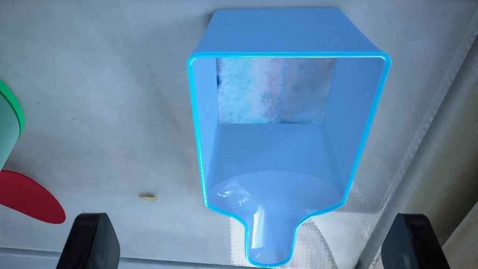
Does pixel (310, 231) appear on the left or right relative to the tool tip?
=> right
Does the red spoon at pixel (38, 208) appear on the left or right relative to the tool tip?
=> left
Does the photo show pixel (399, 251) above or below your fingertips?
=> below
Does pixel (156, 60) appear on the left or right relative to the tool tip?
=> left
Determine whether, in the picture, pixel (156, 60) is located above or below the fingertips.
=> above
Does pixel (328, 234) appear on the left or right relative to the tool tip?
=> right
